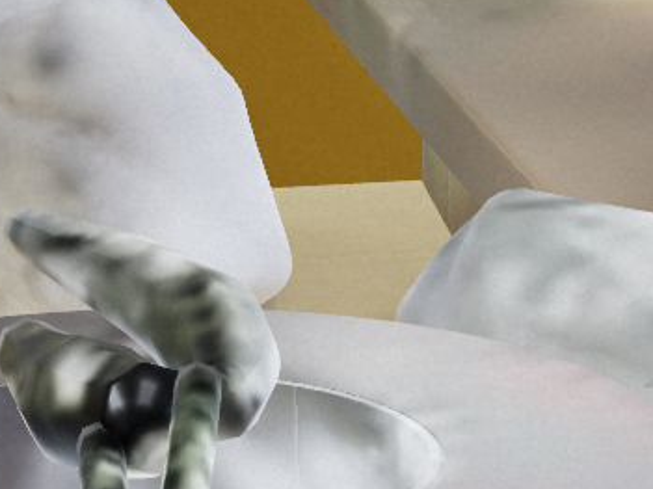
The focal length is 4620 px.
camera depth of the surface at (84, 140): 31 in
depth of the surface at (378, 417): 24 in
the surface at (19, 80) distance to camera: 31 in
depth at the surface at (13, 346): 24 in
